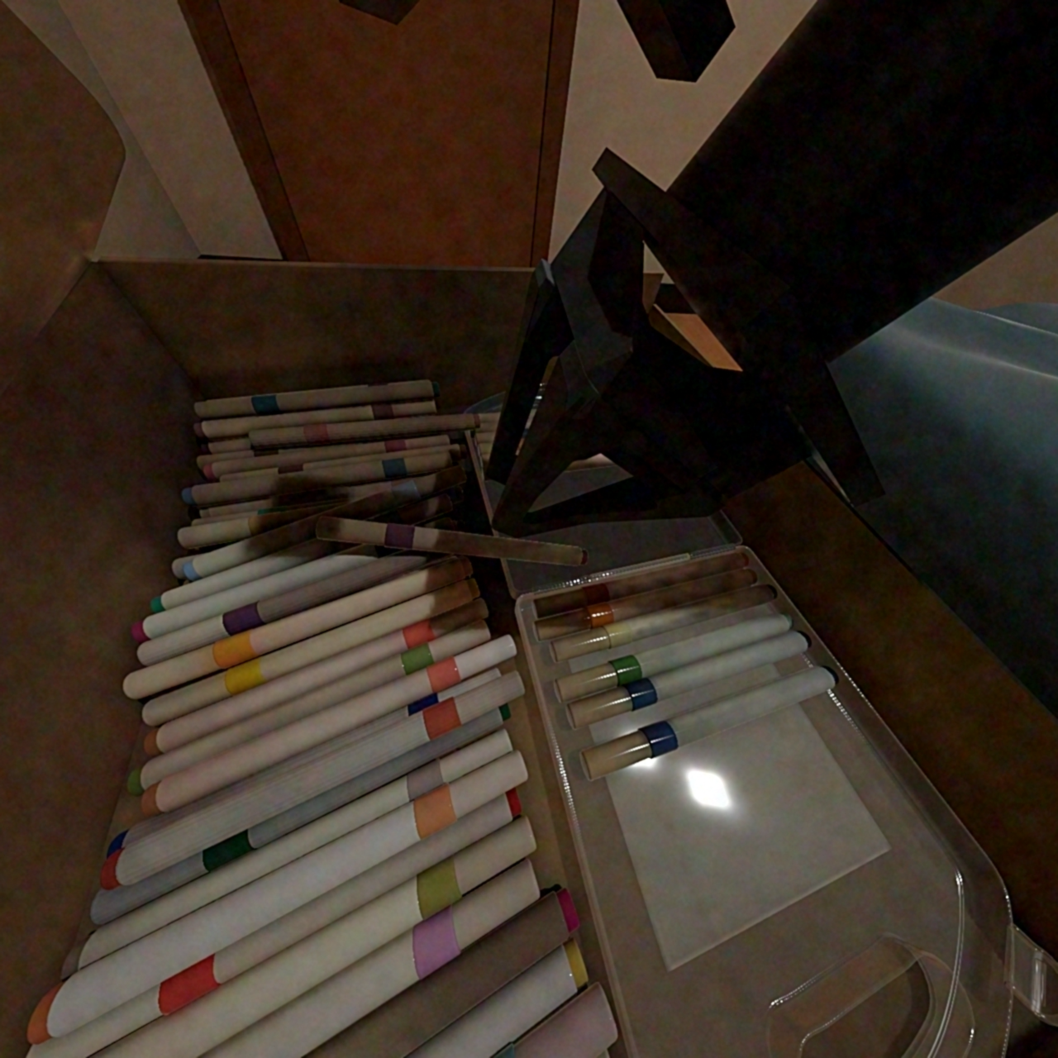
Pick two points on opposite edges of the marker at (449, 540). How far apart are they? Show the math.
True size ≈ 12.5 cm
Edge pixels: (316, 527), (588, 555)
Size in the image = √((588 - 316)² + (555 - 527)²) = 273 px
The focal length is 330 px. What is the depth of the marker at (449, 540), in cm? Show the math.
Distance = focal length · true size / size in the image = 330 · 12.5 / 273 = 15.1 cm
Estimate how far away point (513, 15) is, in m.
0.868
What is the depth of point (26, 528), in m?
0.101
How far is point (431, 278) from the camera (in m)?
0.180
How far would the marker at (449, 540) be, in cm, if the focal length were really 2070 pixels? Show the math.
Distance = focal length · true size / size in the image = 2070 · 12.5 / 273 = 94.8 cm
